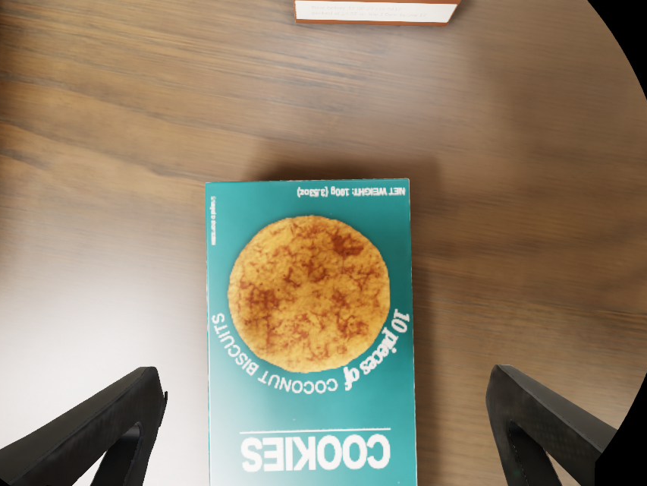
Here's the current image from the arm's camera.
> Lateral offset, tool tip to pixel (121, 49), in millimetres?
left by 97 millimetres
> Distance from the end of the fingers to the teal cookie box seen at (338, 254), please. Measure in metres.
approx. 0.050 metres
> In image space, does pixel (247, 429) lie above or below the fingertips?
below
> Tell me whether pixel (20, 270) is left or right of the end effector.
left
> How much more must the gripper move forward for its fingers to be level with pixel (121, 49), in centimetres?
approx. 13.0 centimetres
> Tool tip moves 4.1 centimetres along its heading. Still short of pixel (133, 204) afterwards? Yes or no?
yes
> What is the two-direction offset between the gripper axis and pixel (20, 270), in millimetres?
left by 144 millimetres; down by 12 millimetres
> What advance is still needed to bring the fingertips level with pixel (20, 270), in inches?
approx. 3.2 inches
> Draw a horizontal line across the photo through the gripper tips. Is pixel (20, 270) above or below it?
above
